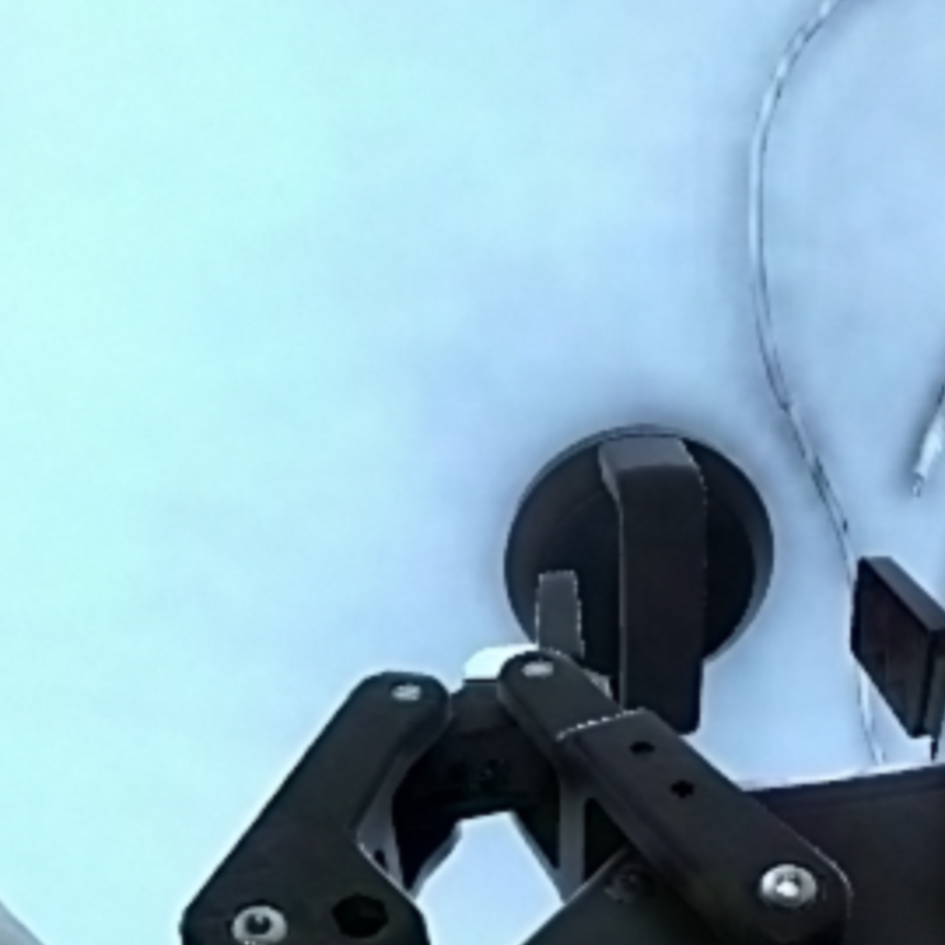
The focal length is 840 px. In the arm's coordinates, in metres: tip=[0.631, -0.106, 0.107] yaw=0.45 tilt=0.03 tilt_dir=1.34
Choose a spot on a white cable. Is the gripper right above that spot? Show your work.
White cable: at (764, 330)
Going straight down, the gripper lands at: (699, 573)
Error right in the image ≈ 0.022 m
Error up in the image ≈ 0.053 m
Image right, in the arm's axes = (cos(yaw), sin(yaw)) = (cos(0.45), sin(0.45)) = (0.900, 0.435)
Image up, in the arm's axes = (-sin(yaw), cos(yaw)) = (-0.435, 0.900)
Move = error right × image right + error up × image up = 0.022 × (0.900, 0.435) + 0.053 × (-0.435, 0.900) = (-0.003, 0.057) m
Goal = tip + move = (0.631, -0.106) + (-0.003, 0.057) = (0.628, -0.049) m
Length of the move = √((-0.003)² + 0.057²) = 0.057 m
Lined up (within 0.02 m)? 0.057 ≥ 0.02, so no
